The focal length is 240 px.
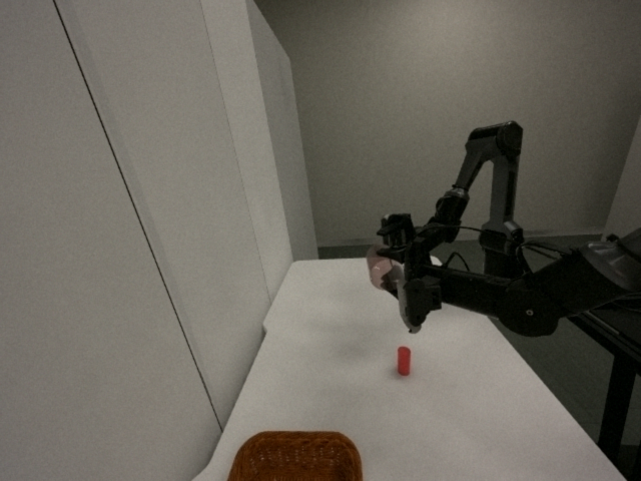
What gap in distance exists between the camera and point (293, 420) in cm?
47.0

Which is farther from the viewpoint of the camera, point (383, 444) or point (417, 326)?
point (383, 444)

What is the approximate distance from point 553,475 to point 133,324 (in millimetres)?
651

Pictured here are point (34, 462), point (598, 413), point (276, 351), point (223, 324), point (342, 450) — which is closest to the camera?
point (34, 462)

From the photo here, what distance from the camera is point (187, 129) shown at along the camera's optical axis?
48.9cm

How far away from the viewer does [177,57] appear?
0.478 m

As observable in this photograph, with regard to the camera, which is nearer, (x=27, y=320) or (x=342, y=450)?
(x=27, y=320)

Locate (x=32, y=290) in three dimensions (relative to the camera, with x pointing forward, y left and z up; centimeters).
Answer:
(23.5, 28.0, -4.8)

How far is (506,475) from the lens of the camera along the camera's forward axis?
0.365 metres

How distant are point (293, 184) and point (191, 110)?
88.1 cm

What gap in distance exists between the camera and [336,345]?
64.3 cm

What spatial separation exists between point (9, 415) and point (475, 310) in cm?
50.7

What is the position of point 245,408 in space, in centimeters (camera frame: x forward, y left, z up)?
(50.1, 15.5, -34.8)

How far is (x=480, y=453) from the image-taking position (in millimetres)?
394

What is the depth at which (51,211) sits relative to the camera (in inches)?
10.05

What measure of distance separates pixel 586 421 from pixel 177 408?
64.19 inches

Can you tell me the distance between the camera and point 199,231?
0.498 m
